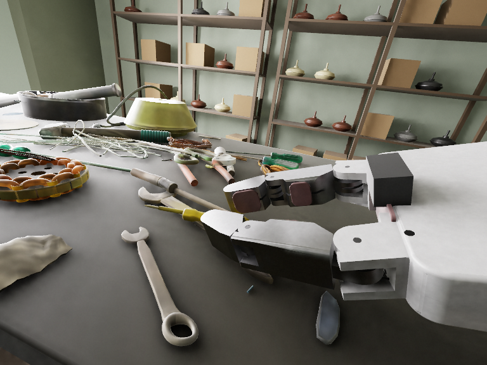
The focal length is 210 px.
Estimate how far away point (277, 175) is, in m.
0.25
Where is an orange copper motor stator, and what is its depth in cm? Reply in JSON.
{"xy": [44, 179], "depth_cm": 26.3}
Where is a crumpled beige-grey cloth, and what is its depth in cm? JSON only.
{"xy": [38, 250], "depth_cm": 18.4}
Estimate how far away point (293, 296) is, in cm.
18.1
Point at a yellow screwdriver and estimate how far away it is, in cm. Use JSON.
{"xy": [197, 215], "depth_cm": 24.7}
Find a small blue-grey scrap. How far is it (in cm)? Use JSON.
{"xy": [328, 328], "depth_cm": 15.5}
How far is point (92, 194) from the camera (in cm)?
29.2
